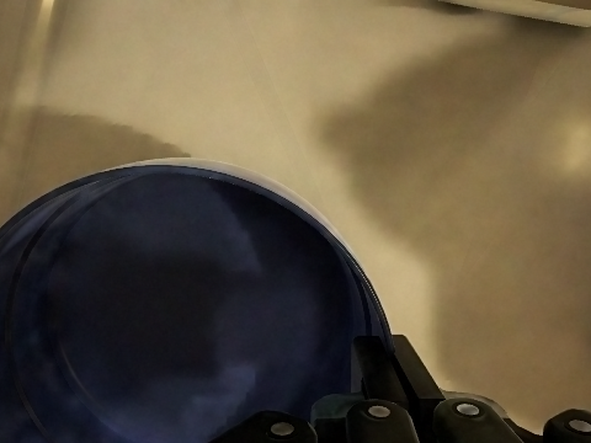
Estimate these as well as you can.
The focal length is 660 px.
Next, the distance between the point at (78, 54) and the point at (587, 426). Give it in cm. 20.8cm
Next, the distance between the point at (19, 191) and the point at (544, 175). Give it in cm. 20.3cm
Next, the distance between the point at (128, 315) and the point at (8, 358). Give it in cm. 3.6cm
distance camera the point at (128, 315)
Give it in cm. 20.2cm
How far away from the viewer does the point at (587, 426) sit? Give it in cm. 11.7cm
Need the farther of the point at (8, 358) and the point at (544, 175) from the camera. the point at (544, 175)
Depth reading at the point at (477, 334)? Give it in cm. 26.9cm
